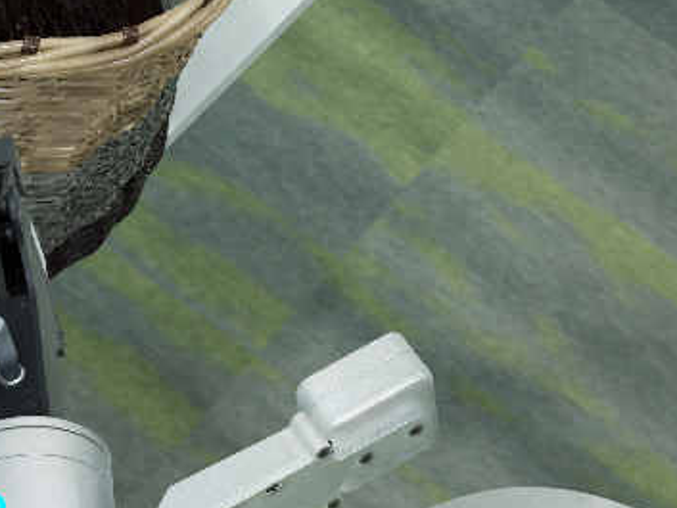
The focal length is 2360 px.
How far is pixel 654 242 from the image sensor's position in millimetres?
2022

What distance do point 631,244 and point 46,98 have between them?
1119 millimetres

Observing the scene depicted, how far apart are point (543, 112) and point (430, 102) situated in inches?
3.96

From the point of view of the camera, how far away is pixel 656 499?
1.89 metres

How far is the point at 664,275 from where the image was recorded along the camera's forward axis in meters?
2.01

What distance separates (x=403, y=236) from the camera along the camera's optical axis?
1980 mm

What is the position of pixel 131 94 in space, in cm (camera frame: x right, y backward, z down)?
(-8.8, -99.9, -6.8)

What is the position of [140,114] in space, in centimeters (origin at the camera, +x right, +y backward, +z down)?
(-8.7, -103.5, -6.2)

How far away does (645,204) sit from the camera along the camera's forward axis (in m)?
2.04

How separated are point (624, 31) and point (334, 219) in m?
0.35

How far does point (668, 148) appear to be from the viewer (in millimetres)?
2076

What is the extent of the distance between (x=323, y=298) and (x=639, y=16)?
1.429ft

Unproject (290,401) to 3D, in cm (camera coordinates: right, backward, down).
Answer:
(-3.8, -187.9, 11.8)

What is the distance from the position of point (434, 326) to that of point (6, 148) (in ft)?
3.54

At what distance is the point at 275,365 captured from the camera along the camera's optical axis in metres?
1.89

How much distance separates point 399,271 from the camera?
196.2cm

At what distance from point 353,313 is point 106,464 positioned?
114.3cm

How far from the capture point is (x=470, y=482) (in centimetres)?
187.0
